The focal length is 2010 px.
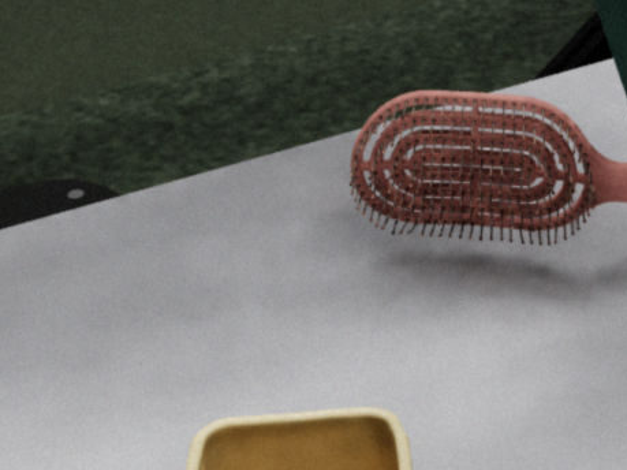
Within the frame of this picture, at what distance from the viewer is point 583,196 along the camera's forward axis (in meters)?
0.982

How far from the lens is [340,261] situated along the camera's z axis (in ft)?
3.368

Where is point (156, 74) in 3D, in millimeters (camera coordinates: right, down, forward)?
(-189, -194, 2427)

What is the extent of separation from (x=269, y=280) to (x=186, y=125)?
1327 mm

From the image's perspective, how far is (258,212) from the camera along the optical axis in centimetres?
106.7

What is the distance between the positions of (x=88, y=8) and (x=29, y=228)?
5.040 feet

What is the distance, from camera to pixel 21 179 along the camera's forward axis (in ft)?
7.410

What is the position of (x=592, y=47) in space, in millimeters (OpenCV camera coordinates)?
(300, -202, 2156)

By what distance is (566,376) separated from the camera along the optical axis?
3.086 ft

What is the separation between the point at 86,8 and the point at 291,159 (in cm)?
151.1

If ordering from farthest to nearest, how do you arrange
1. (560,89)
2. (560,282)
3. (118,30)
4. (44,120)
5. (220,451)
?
(118,30)
(44,120)
(560,89)
(560,282)
(220,451)

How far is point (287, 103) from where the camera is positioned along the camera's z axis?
235.4 cm

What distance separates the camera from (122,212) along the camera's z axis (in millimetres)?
1076

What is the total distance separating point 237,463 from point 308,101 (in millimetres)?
1601

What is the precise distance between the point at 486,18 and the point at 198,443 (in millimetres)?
1789

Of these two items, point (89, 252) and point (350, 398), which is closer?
point (350, 398)

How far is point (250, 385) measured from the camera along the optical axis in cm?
95.0

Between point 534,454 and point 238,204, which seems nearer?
point 534,454

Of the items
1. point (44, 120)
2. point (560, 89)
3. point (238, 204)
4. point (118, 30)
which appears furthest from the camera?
point (118, 30)

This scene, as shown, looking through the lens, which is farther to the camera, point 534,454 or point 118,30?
point 118,30

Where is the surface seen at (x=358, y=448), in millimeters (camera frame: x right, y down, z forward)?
(17, 82, 770)

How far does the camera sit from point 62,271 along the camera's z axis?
103.5 cm

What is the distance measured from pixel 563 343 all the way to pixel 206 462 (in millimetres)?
257
